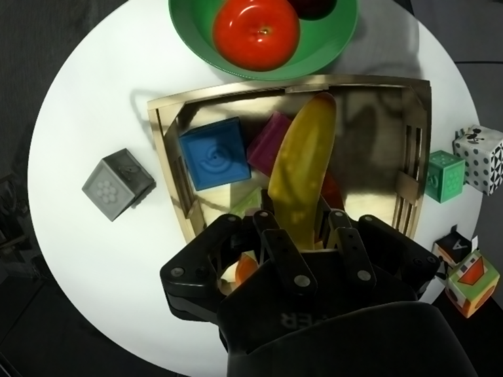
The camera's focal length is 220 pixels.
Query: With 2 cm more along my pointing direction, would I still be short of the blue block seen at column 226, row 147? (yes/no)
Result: yes
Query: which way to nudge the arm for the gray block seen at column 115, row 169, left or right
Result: left
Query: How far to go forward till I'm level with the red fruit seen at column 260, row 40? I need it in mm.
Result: 17 mm
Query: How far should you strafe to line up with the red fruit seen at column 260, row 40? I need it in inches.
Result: left: 0.9 in
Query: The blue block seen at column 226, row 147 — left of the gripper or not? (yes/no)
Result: yes
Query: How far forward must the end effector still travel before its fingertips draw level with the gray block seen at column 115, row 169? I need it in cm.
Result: 4.4 cm
